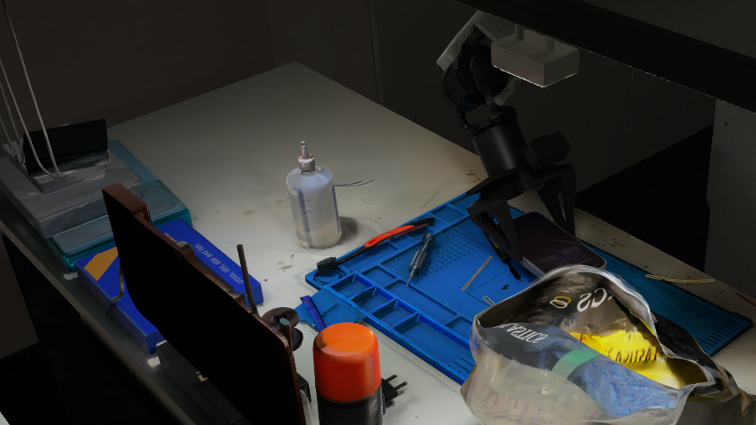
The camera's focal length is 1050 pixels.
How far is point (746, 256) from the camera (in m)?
1.416
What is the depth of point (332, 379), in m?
0.850
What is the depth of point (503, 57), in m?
0.760
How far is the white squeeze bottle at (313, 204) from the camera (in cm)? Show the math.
Real size ≈ 10.3 cm
Edges: (308, 170), (320, 248)
Size in pixels = √((320 − 308)² + (248 − 170)²) = 79 px
Distance from the camera = focal length × real size ÷ size in pixels = 1050 × 10.3 ÷ 79 = 136.9 cm
